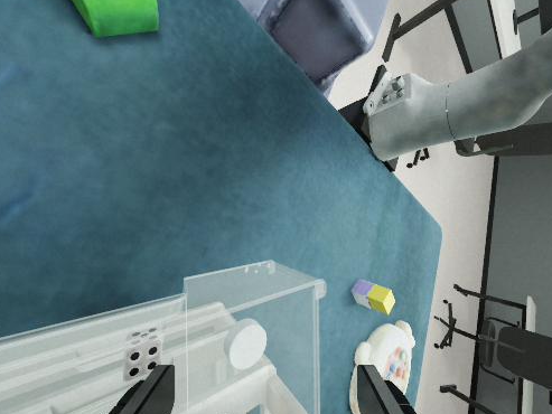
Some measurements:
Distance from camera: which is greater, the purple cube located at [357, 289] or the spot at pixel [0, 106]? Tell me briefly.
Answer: The purple cube located at [357, 289], it's more distant.
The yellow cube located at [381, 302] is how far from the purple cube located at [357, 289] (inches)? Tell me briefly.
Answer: Straight line: 2.1 inches.
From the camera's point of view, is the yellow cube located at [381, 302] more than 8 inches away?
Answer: yes
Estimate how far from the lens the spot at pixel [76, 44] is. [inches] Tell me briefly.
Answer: Somewhere near 7.6 inches.
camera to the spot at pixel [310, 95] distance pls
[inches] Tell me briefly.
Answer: Its depth is about 14.3 inches.
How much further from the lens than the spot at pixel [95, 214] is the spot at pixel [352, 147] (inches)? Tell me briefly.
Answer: I'd say 9.1 inches.
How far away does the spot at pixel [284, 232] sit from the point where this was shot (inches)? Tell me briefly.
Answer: Roughly 13.1 inches from the viewpoint.
